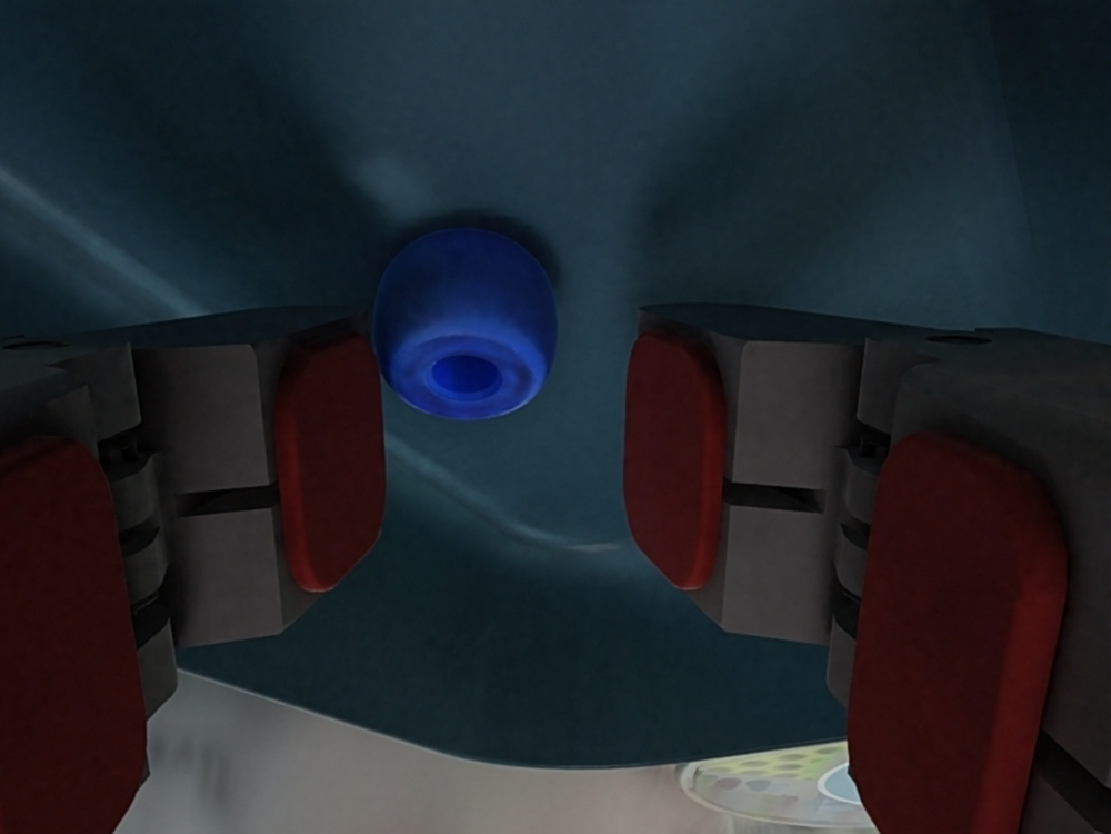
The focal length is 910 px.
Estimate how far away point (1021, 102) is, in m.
0.11
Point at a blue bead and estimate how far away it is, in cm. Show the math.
Pixel: (481, 356)
Endpoints: (464, 228), (464, 419)
Apparent span = 419 - 228 = 191 px
True span ≈ 2.9 cm
Distance from the camera = focal length · true span / apparent span = 910 · 2.9 / 191 = 13.8 cm
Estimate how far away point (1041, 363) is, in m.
0.07
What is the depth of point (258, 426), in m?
0.10
